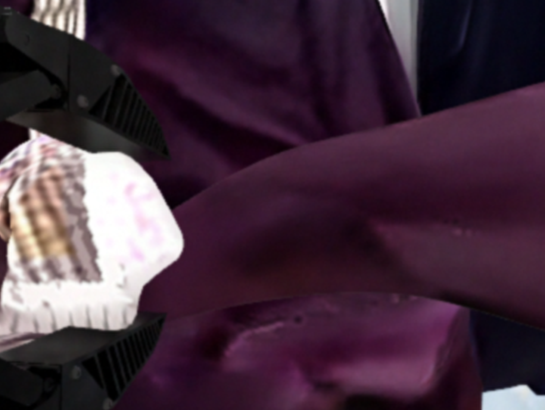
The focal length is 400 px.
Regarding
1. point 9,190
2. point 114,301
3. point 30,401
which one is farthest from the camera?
point 9,190

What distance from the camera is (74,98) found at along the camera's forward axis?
0.395 ft

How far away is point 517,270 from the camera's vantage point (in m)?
0.188

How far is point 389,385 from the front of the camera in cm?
34.7

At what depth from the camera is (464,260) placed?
19.7cm

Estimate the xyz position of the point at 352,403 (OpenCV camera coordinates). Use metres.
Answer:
(0.078, 0.192, 0.365)

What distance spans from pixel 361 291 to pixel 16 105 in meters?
0.180

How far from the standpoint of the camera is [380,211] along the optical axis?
212 millimetres

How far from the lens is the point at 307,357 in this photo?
336 mm

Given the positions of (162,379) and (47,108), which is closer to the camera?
(47,108)

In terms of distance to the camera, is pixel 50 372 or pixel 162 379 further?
pixel 162 379

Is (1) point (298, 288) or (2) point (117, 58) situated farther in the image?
(2) point (117, 58)

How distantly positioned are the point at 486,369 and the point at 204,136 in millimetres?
369

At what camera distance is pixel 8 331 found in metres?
0.166

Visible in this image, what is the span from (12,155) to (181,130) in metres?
0.131

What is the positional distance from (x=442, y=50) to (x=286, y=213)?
0.229 m

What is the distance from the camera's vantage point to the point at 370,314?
1.103 ft

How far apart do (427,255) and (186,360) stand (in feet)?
0.694

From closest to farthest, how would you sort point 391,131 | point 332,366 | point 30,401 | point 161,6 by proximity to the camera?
1. point 30,401
2. point 391,131
3. point 161,6
4. point 332,366

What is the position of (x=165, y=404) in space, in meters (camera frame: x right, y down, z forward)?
(-0.086, 0.162, 0.317)

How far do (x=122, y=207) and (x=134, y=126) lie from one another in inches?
1.18

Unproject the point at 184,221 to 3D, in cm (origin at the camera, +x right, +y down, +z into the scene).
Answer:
(-5.0, 1.0, 23.4)

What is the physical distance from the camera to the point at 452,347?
1.195 ft
